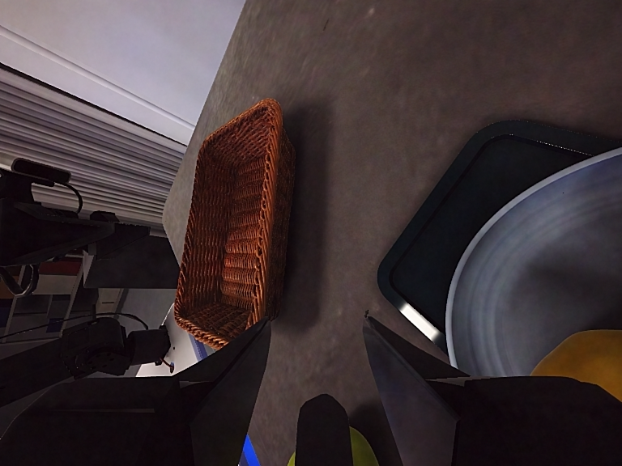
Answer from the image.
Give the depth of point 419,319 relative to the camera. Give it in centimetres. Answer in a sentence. I'd estimate 19.1 cm.
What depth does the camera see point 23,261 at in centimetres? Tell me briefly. Looks like 22.4 cm.
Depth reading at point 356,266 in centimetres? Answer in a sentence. The camera is 24.6 cm from point 356,266.
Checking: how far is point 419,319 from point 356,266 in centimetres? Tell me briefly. Straight line: 7.5 cm.
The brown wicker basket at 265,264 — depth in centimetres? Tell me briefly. Depth: 24.5 cm.
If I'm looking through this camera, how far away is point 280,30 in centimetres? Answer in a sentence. That's 42.4 cm.
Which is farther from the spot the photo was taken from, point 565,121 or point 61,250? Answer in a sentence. Point 61,250 is the farther one.
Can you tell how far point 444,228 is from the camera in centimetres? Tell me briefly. Maybe 19.4 cm.
